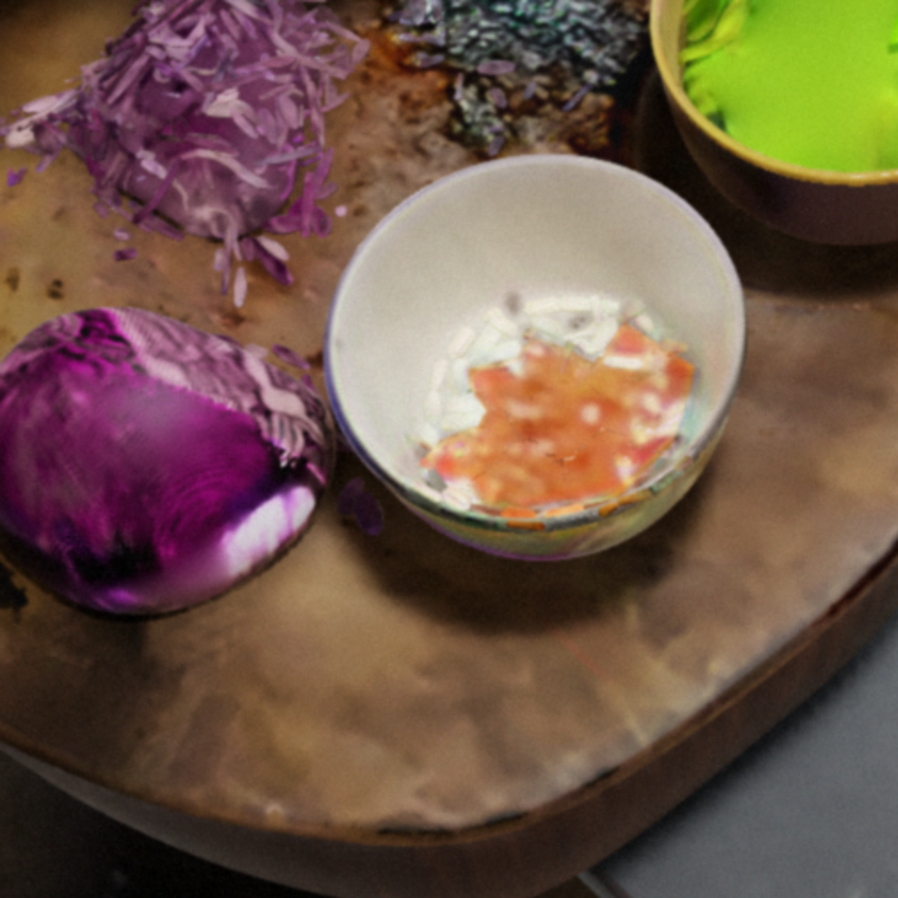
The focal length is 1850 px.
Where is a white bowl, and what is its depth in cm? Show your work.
Position in the image: (490, 263)
Edge pixels: (395, 495), (686, 204)
Apparent span = sqrt((686 - 395)**2 + (495 - 204)**2) = 412 px
True span ~ 11.0 cm
Depth = focal length * true span / apparent span = 1850 * 11.0 / 412 = 49.4 cm
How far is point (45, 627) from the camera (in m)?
0.527
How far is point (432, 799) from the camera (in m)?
0.487
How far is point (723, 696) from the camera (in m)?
0.487
